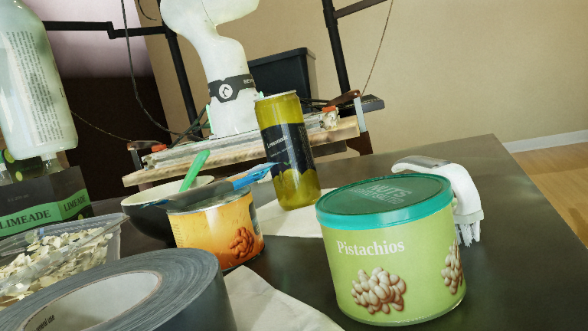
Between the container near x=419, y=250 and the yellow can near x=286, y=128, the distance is twenty-eight centimetres.
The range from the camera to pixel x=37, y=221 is sixty-five centimetres.
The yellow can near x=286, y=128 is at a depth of forty-eight centimetres.
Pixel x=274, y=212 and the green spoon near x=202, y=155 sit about fourteen centimetres from each other.
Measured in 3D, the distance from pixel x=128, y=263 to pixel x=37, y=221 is forty-five centimetres.
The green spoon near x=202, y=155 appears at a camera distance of fifty-eight centimetres.
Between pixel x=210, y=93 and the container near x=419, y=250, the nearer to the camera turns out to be the container near x=419, y=250.
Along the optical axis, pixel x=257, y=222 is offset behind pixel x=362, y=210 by seventeen centimetres.
